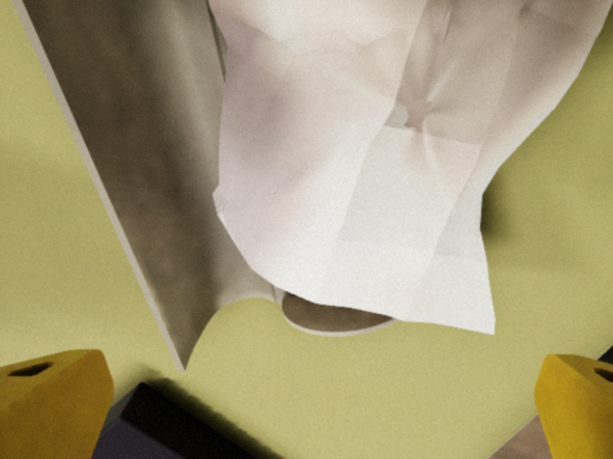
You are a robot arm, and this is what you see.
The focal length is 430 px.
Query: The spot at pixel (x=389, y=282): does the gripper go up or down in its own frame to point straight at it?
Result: down
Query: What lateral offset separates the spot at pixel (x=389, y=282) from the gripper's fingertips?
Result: right: 23 millimetres
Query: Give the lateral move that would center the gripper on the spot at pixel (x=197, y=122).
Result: left: 50 millimetres
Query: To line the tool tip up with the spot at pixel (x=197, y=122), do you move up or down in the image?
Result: up
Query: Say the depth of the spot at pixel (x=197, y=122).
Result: 168 millimetres
